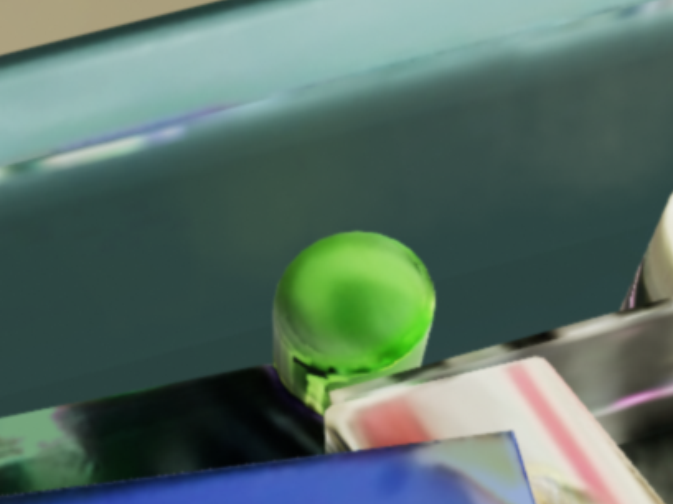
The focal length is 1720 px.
<question>Along the viewing direction, how far away is the green cylinder at x=363, y=294 in cm? Format: JSON</question>
<answer>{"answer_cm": 25.8}</answer>
<question>Along the viewing direction, how far away is the surface at x=207, y=190 in cm? Format: JSON</question>
<answer>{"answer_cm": 27.3}</answer>
<question>Along the viewing direction, how far away is the surface at x=441, y=312 in cm? Format: JSON</question>
<answer>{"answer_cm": 33.2}</answer>
